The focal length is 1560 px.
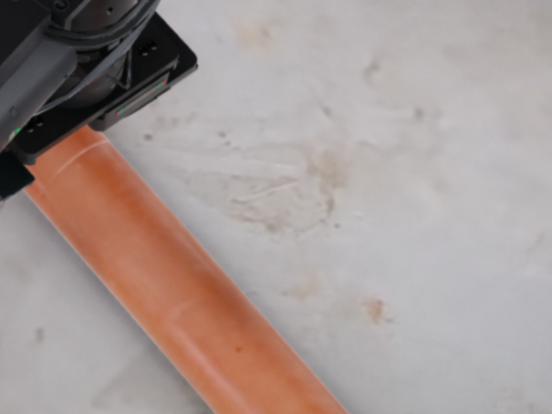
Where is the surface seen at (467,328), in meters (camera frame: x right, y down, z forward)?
(0.116, 0.073, 0.939)

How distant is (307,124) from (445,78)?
0.322 ft

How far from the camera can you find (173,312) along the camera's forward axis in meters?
0.86

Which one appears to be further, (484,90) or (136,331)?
(484,90)

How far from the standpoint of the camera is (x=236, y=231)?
942mm

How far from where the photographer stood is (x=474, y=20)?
102.0 centimetres

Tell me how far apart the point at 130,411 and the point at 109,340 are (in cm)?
4.4

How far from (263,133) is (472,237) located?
144 millimetres

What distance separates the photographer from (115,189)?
0.88 metres

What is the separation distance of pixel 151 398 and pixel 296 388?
96 millimetres

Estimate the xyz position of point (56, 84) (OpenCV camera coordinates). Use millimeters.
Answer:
(-98, -55, 692)

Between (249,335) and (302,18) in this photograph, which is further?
(302,18)

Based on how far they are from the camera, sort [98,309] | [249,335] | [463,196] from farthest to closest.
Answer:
1. [463,196]
2. [98,309]
3. [249,335]

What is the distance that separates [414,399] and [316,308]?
79 millimetres

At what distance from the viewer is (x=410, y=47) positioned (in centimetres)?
100.6

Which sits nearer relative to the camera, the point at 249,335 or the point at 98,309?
the point at 249,335

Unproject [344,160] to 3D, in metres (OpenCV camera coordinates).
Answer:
(0.043, -0.029, 0.969)

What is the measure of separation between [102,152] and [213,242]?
94 mm

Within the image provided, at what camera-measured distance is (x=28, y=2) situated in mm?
660

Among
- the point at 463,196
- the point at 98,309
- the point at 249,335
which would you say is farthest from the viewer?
the point at 463,196

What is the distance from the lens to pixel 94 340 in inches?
35.60

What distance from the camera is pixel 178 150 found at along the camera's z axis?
0.96 meters

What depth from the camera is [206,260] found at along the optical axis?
0.88 metres
